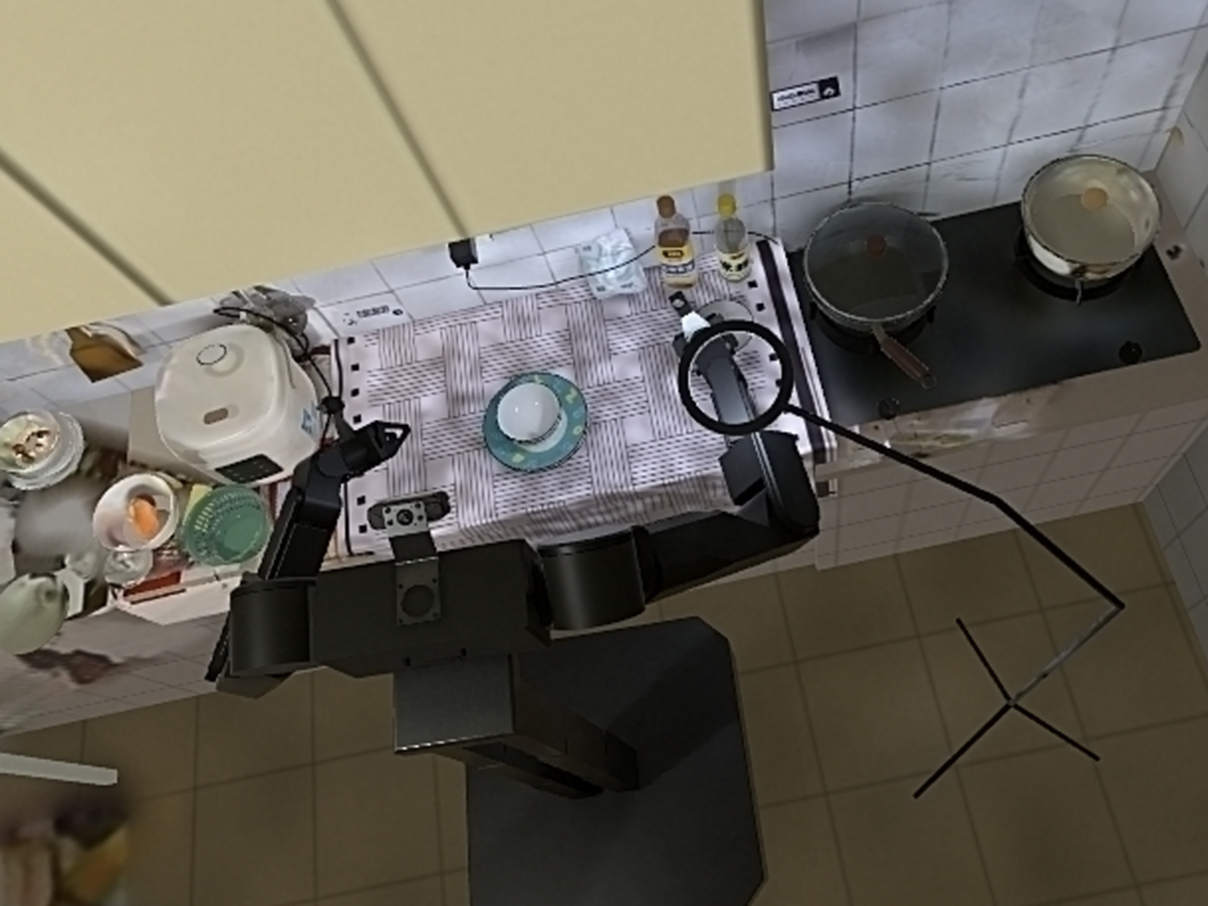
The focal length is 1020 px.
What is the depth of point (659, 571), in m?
1.295
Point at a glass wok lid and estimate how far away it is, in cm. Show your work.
Position in the image: (855, 268)
Opposite edges: (803, 262), (945, 262)
Size in pixels = 945 − 803 = 142 px
Physical size ≈ 25.7 cm
Depth = focal length × physical size / size in pixels = 1020 × 25.7 / 142 = 184.6 cm
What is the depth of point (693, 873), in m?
2.070
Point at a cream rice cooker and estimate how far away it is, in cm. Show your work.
Position in the image: (233, 377)
Opposite edges: (210, 331), (262, 485)
Size in pixels = √((262 − 210)² + (485 − 331)²) = 163 px
Physical size ≈ 29.8 cm
Depth = focal length × physical size / size in pixels = 1020 × 29.8 / 163 = 186.5 cm
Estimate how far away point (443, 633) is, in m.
1.200
